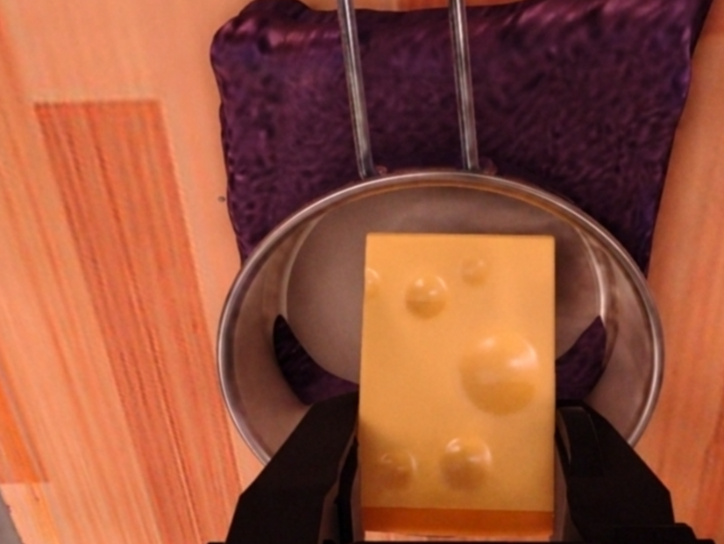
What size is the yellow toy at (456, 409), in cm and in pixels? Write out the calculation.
Physical size ≈ 5.8 cm
Opposite edges: (455, 535), (458, 234)
Apparent size = sqrt((458 - 455)^2 + (535 - 234)^2) = 301 px
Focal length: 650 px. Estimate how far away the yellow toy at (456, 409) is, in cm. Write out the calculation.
Depth = focal length * physical size / apparent size = 650 * 5.8 / 301 = 12.5 cm
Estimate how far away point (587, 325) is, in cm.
17.2
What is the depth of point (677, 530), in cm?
9.9
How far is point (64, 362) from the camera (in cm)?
19.3
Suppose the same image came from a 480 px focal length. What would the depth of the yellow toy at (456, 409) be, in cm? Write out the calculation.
Depth = focal length * physical size / apparent size = 480 * 5.8 / 301 = 9.2 cm
